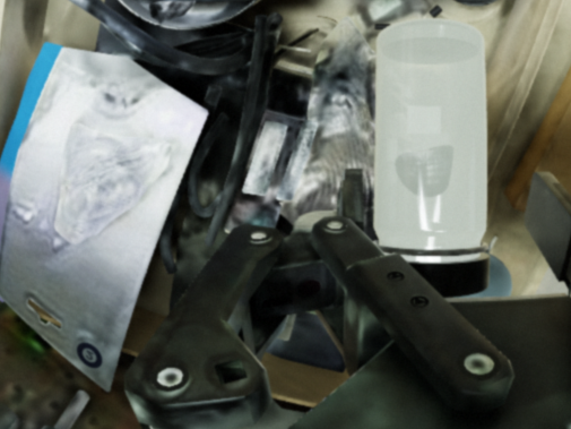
which one closer to camera, point (502, 131) or the flat white packet near (65, 246)?
A) point (502, 131)
B) the flat white packet near (65, 246)
Answer: A) point (502, 131)
which one closer to camera, point (526, 386) or the translucent container near (418, 192)?
A) point (526, 386)
B) the translucent container near (418, 192)
Answer: A) point (526, 386)
which one closer to camera, point (345, 315) or point (127, 127)?
A) point (127, 127)
B) point (345, 315)
Answer: B) point (345, 315)
Camera distance of point (118, 48)?
A) 0.220 meters
B) 0.140 meters
Answer: A) 0.220 meters
